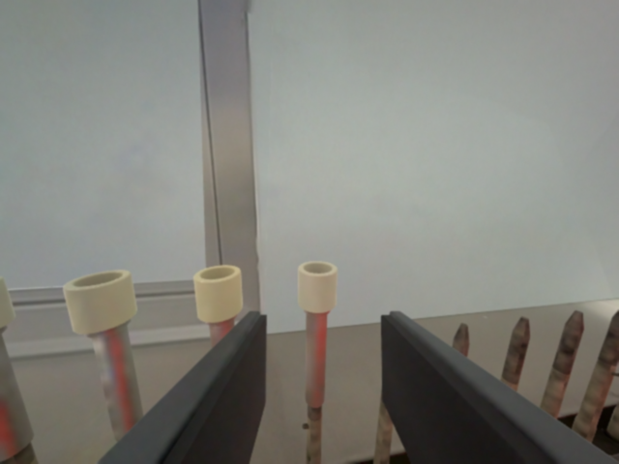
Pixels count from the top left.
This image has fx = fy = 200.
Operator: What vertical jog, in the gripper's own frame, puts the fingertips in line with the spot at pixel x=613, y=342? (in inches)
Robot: 1.8 in down
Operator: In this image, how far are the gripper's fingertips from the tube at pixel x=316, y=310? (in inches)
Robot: about 1.4 in
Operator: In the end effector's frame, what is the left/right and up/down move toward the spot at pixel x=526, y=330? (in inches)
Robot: 5.9 in to the right; 1.0 in down
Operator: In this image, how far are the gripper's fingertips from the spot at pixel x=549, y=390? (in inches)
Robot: about 9.2 in
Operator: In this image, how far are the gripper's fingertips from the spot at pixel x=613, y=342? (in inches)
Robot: about 10.6 in
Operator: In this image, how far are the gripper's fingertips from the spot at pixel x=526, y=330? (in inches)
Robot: about 6.6 in
